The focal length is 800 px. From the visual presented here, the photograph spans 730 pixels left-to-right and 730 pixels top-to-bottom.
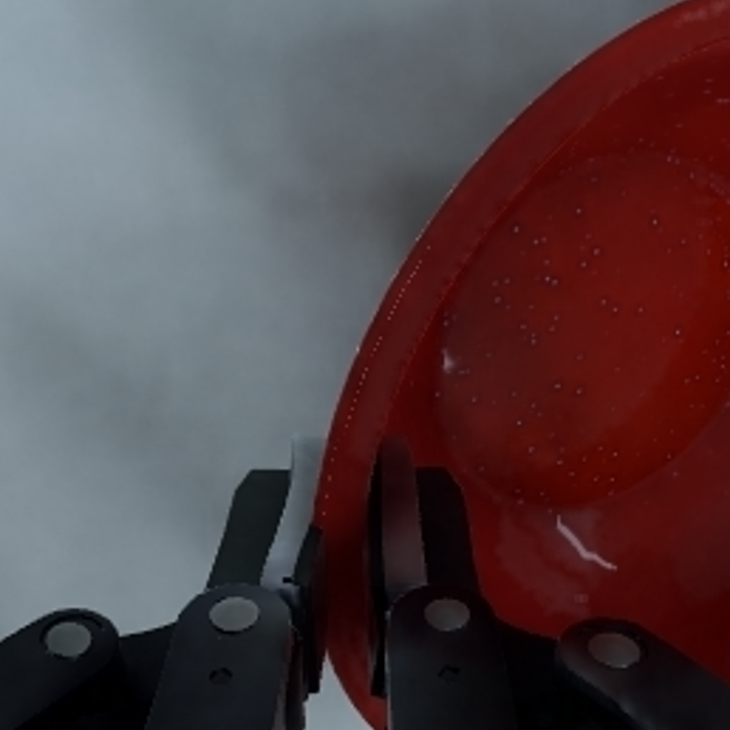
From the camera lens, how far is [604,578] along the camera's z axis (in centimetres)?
18.5

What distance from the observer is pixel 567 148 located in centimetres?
14.1

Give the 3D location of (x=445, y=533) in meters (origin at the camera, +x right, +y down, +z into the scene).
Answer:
(0.011, 0.023, 0.104)

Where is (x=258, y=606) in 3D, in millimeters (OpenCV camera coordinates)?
(-12, 27, 84)

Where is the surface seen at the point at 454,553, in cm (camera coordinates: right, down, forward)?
(1.1, 2.4, 10.0)

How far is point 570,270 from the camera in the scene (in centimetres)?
15.7

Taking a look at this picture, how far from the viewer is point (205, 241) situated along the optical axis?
161mm

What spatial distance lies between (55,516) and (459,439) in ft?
0.318

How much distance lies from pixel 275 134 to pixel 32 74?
2.00 inches

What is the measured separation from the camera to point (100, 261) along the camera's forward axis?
157 millimetres

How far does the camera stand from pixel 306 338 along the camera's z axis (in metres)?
0.178

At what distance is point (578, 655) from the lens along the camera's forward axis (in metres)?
0.077

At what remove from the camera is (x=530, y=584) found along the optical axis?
0.178 m

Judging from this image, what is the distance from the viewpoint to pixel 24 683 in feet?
0.235

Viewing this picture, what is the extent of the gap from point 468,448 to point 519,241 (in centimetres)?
4.6
